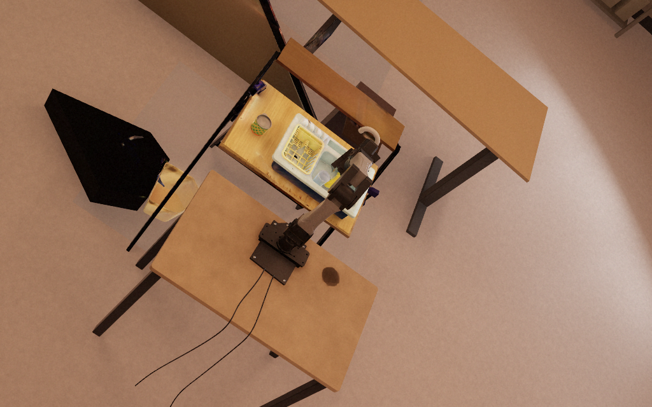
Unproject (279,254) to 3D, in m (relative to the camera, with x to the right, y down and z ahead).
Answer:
(-0.165, 0.184, 2.879)

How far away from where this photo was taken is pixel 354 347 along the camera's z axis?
2.888 m

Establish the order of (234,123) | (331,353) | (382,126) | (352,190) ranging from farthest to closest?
1. (382,126)
2. (234,123)
3. (331,353)
4. (352,190)

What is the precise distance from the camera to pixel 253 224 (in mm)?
2886

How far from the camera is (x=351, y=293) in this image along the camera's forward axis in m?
2.985

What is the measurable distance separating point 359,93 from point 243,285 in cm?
102.1

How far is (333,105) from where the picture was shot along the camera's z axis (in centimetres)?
322.4

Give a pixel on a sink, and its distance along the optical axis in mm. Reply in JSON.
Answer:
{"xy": [334, 151], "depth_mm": 3095}

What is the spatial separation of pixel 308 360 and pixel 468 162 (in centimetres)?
176.0

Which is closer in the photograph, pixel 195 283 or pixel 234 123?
pixel 195 283

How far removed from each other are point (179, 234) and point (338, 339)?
68.0 centimetres

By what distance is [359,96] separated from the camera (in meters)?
3.310

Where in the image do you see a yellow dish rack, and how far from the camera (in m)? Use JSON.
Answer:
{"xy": [301, 132], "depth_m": 3.045}

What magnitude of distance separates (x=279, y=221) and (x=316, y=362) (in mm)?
534

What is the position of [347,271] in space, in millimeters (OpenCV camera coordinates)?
(83, 257, 3021)

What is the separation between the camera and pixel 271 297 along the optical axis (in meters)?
2.792

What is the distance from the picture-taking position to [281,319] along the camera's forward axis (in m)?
2.773

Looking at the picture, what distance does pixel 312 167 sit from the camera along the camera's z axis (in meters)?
2.991

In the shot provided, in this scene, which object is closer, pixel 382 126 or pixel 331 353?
pixel 331 353
